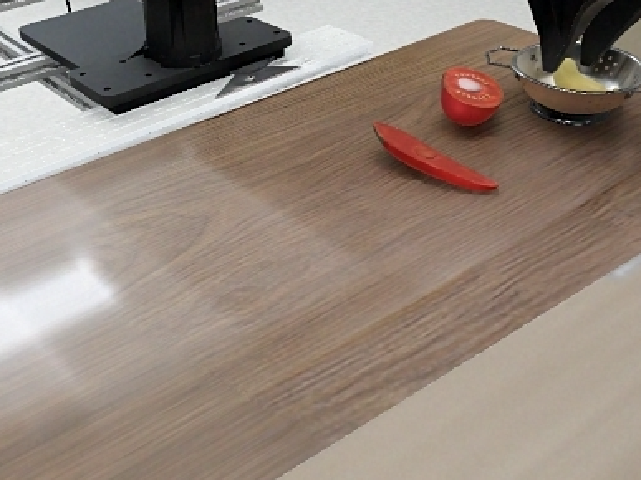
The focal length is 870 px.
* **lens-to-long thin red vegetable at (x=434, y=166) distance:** 608 millimetres
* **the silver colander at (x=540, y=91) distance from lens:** 674 millimetres
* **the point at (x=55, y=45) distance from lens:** 798 millimetres
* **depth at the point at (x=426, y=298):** 508 millimetres
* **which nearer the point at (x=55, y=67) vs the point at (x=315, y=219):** the point at (x=315, y=219)
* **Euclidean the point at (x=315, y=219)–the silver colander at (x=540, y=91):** 218 millimetres
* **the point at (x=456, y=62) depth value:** 789 millimetres
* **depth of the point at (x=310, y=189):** 605 millimetres
